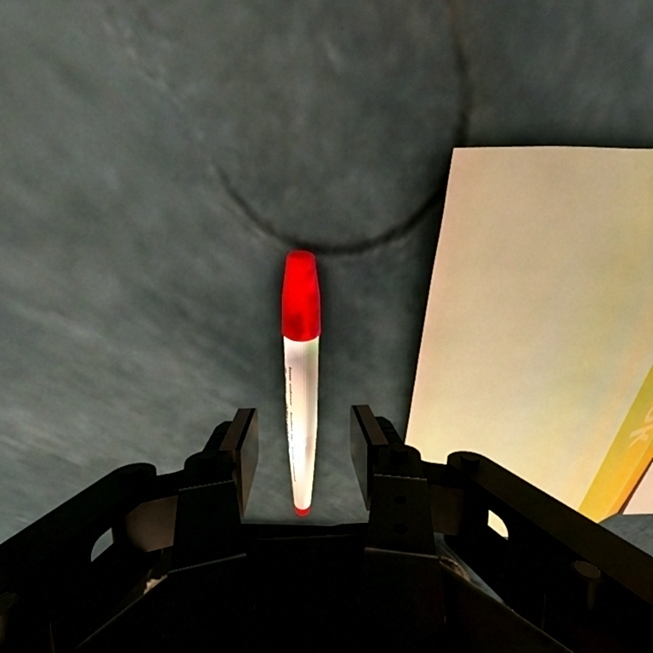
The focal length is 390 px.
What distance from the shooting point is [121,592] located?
0.299 feet

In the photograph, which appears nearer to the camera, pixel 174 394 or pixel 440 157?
pixel 440 157

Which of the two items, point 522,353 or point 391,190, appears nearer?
point 391,190

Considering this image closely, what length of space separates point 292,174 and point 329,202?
1.6 cm

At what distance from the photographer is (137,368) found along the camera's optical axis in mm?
168

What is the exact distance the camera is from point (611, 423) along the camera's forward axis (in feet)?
0.598

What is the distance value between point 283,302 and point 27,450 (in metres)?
0.150

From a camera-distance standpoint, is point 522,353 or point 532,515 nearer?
point 532,515

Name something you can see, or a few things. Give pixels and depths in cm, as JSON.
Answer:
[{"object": "white marker", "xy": [297, 373], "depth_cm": 15.8}]

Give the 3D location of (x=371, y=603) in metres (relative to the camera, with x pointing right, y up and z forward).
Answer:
(0.006, -0.038, 0.054)

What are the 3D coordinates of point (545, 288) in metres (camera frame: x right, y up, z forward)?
(0.083, 0.014, 0.148)

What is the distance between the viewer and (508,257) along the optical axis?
14.1 centimetres

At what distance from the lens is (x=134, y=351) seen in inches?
6.46

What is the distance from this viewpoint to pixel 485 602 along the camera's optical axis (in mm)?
64

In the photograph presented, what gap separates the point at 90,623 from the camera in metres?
0.083

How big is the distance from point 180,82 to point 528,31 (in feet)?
0.349

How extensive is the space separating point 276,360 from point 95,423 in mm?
92

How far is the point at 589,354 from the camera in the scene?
0.163 metres
